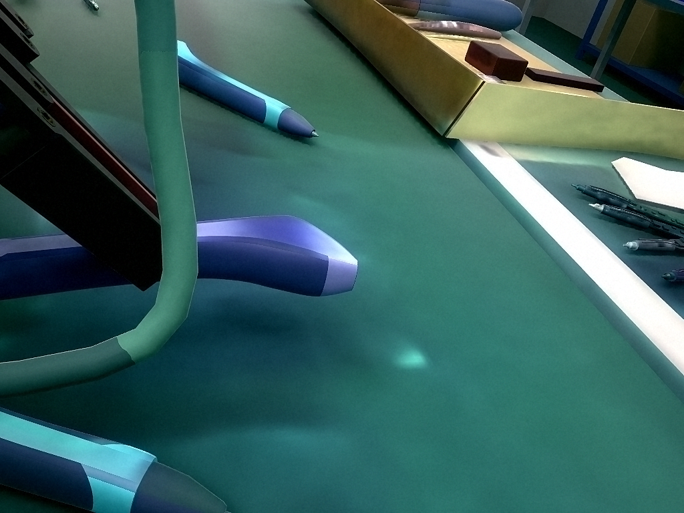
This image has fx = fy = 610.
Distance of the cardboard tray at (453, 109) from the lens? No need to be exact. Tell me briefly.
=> Looks like 50 cm.
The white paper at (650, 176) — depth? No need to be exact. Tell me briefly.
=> Roughly 53 cm.
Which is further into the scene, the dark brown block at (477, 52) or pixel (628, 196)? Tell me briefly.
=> The dark brown block at (477, 52) is further.
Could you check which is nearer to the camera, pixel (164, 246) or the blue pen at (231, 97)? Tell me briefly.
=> Going with pixel (164, 246).
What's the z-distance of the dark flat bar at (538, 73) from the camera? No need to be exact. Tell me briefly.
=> Maybe 73 cm.
